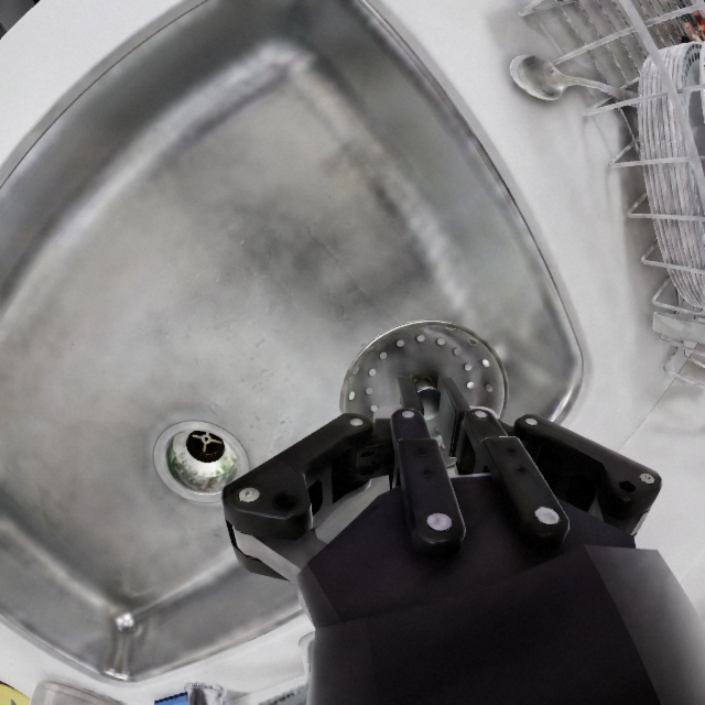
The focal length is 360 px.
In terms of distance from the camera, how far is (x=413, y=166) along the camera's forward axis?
28.2 cm

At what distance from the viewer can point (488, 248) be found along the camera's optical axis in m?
0.28

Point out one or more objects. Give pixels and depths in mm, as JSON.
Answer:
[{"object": "white dish rack", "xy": [672, 96], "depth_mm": 108}, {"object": "steel spoon", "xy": [546, 82], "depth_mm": 181}]

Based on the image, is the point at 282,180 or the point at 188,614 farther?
the point at 188,614

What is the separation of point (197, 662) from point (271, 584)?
0.520ft

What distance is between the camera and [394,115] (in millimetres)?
241

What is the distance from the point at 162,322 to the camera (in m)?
0.31

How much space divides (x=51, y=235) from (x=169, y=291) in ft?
0.43

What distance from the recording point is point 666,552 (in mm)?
196

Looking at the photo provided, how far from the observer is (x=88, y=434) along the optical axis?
321 millimetres

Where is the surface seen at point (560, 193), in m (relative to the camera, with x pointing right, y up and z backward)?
(0.147, 0.112, -0.210)

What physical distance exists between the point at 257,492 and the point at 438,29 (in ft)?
0.87

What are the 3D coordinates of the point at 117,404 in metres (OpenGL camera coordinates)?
(-0.246, -0.055, -0.322)

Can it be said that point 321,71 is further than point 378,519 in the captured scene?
Yes

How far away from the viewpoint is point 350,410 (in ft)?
0.58

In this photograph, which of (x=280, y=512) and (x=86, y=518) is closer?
(x=280, y=512)

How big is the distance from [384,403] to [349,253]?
7.42 inches

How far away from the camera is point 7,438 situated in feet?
0.94
